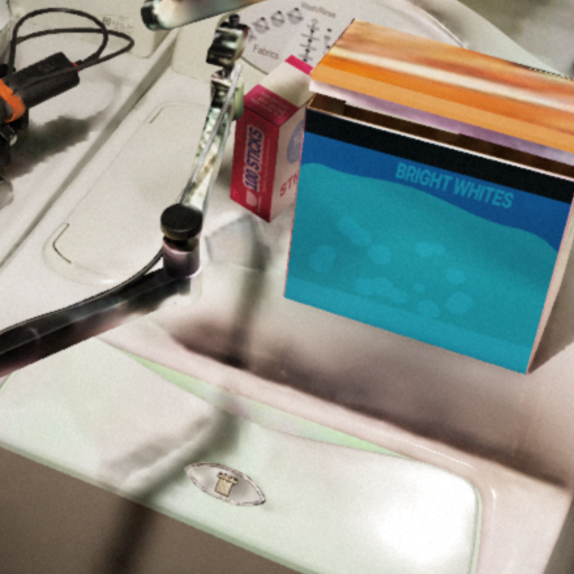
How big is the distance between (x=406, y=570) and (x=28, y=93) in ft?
2.083

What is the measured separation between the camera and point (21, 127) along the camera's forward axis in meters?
2.028

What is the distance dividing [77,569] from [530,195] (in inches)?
26.96

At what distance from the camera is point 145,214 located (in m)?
2.024

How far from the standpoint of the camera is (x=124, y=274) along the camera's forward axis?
1957 millimetres

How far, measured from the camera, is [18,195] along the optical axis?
81.02 inches

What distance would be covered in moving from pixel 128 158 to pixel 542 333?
0.530 m

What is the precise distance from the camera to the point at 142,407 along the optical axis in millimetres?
1883

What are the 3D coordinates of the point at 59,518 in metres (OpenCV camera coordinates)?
(-0.252, 0.256, 1.957)

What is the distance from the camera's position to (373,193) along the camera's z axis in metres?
1.805

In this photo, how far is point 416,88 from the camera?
68.68 inches

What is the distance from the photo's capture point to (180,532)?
73.69 inches

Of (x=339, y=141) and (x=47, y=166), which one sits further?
(x=47, y=166)

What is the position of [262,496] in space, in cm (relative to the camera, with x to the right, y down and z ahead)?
(-2.5, 21.6, 183.1)

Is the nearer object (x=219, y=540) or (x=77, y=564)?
(x=219, y=540)

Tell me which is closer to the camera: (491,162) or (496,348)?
(491,162)

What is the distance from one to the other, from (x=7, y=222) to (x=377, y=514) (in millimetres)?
555
